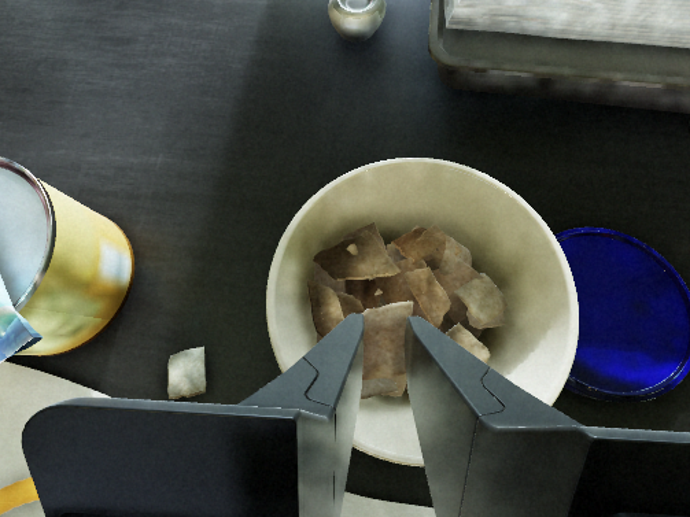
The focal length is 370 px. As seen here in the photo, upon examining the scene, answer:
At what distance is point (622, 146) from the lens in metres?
0.222

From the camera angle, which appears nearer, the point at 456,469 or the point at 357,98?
the point at 456,469

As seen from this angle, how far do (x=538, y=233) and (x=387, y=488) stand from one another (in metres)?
0.135

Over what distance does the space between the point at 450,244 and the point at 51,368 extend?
0.216 meters

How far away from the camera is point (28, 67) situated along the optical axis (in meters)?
0.250

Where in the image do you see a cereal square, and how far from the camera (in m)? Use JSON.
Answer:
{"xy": [456, 311], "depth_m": 0.162}

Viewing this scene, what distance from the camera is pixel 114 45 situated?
0.830 feet

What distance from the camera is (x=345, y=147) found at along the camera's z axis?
8.91 inches

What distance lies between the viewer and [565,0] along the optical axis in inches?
7.33

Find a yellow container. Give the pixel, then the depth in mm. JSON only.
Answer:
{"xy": [70, 295], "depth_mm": 164}

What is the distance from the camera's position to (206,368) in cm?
19.2

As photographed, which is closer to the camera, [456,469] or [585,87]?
[456,469]

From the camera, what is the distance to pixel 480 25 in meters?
0.207

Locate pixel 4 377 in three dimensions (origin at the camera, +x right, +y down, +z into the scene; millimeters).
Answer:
(-174, 61, 186)

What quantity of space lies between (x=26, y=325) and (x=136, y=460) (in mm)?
139

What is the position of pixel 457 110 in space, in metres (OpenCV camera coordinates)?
(0.071, -0.093, 0.232)

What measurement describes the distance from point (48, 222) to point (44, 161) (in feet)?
0.373

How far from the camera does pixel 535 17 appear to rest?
0.198m

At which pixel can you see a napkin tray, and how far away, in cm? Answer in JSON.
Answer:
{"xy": [650, 80], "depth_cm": 19.3}

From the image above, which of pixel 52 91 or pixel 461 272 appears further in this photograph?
pixel 52 91
